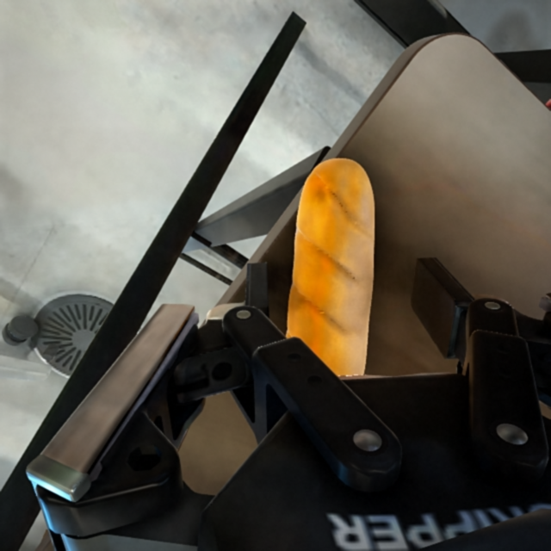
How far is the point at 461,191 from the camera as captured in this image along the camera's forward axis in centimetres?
16.4

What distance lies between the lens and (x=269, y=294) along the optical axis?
0.178m

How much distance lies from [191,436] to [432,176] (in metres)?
0.155

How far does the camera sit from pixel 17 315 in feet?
3.120

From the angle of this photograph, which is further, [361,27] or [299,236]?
[361,27]

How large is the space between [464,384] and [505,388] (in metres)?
0.012

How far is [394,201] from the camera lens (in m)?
0.164

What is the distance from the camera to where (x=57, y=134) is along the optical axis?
808 millimetres

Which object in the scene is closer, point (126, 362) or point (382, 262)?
point (126, 362)

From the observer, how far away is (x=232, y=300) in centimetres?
17.8

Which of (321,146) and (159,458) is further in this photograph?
(321,146)

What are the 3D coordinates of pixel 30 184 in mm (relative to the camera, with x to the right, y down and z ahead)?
(-469, -174, 841)

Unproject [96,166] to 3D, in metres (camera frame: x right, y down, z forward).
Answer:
(-0.340, -0.207, 0.836)

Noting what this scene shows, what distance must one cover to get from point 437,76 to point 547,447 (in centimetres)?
12.0

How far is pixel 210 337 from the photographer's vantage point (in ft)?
0.405

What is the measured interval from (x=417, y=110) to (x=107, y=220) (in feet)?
2.712

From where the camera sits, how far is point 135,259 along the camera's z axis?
91.8 centimetres
